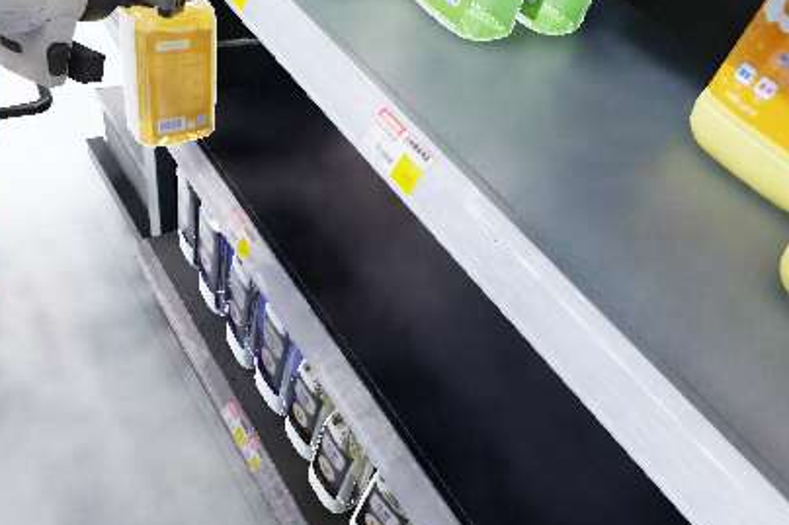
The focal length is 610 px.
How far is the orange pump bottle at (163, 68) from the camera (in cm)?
67.7
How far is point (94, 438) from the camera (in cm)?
98.0
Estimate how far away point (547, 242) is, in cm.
38.8
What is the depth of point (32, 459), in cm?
93.6
